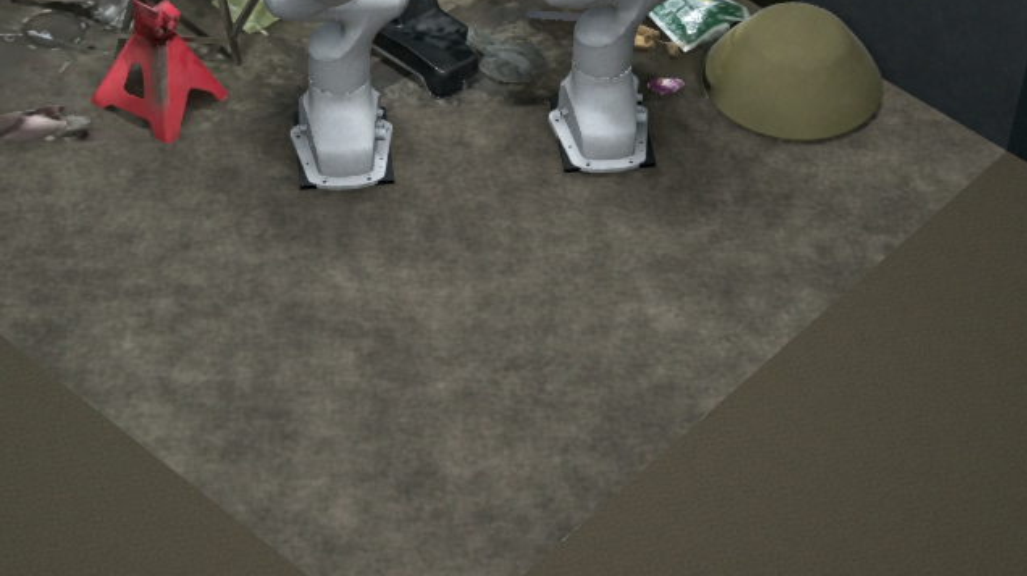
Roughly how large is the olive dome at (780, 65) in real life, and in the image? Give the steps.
True size ≈ 28.7 cm
Endpoints: (742, 22), (842, 133)
Apparent size = √((842 − 742)² + (133 − 22)²) = 149 px
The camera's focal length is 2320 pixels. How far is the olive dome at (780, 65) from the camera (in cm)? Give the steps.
Distance from the camera = focal length × true size / apparent size = 2320 × 28.7 / 149 = 446.9 cm
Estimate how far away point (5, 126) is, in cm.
421.1
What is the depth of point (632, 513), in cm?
366.5
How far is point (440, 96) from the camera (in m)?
4.362
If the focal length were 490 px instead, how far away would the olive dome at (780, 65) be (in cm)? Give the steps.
Distance from the camera = focal length × true size / apparent size = 490 × 28.7 / 149 = 94.4 cm
